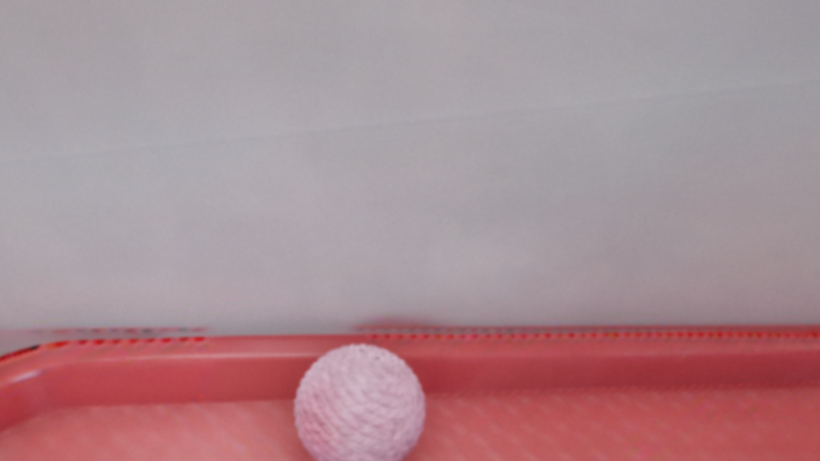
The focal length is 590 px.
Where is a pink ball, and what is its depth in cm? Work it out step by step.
Position in the image: (334, 408)
Endpoints: (295, 403), (424, 417)
Size in pixels = √((424 − 295)² + (417 − 403)²) = 130 px
Physical size ≈ 3.9 cm
Depth = focal length × physical size / size in pixels = 590 × 3.9 / 130 = 17.7 cm
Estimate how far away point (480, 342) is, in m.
0.201
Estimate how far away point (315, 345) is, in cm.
20.0
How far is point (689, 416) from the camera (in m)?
0.204
